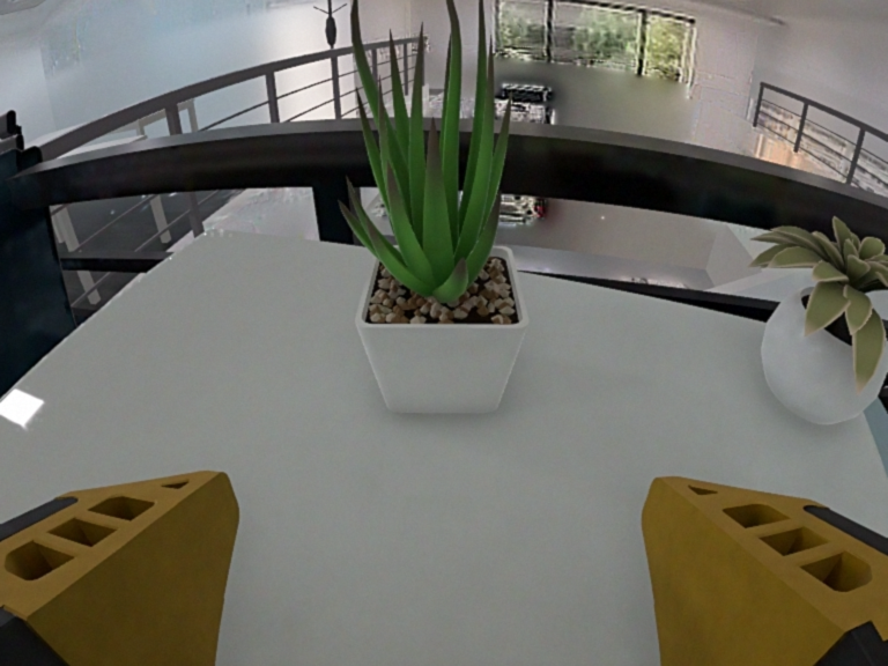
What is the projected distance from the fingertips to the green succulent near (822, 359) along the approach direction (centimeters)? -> ~4.6 centimeters
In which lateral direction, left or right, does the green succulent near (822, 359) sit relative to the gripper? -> right
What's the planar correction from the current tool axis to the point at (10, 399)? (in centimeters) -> left by 21.7 centimeters, then down by 2.5 centimeters
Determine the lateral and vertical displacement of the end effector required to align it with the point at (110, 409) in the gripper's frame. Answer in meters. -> left by 0.141 meters, then down by 0.025 meters
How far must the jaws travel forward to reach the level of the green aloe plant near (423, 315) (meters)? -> ~0.061 meters
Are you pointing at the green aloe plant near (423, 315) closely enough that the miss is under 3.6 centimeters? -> yes
